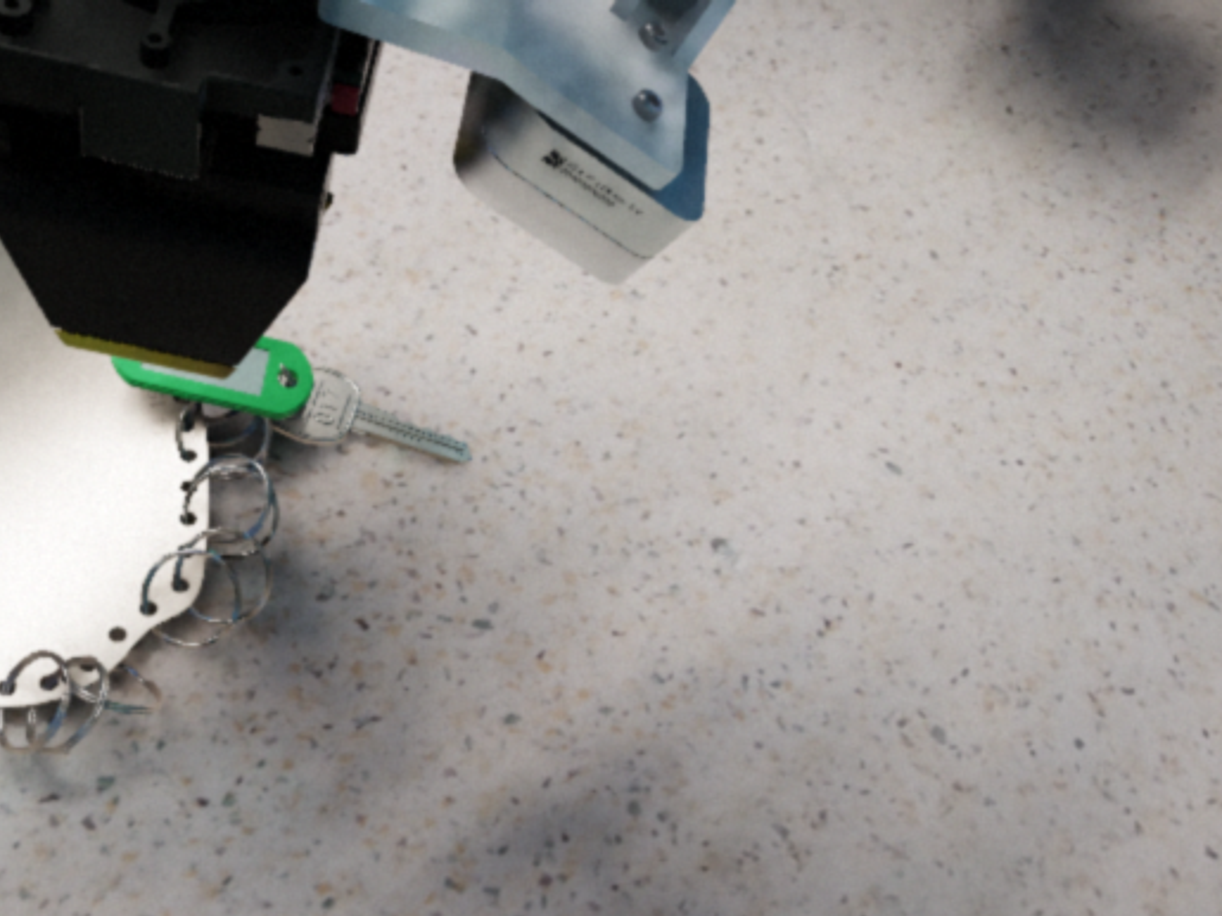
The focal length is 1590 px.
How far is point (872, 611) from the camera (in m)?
0.416
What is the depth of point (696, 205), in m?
0.289
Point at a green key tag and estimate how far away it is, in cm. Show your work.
Pixel: (321, 392)
Opposite edges: (283, 434), (308, 358)
Size in the image = √((308 - 283)² + (434 - 358)²) = 80 px
True size ≈ 2.1 cm
Distance from the camera = focal length · true size / size in the image = 1590 · 2.1 / 80 = 41.7 cm
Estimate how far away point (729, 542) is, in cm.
41.9
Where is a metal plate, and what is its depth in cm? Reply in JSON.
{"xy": [96, 482], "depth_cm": 37.9}
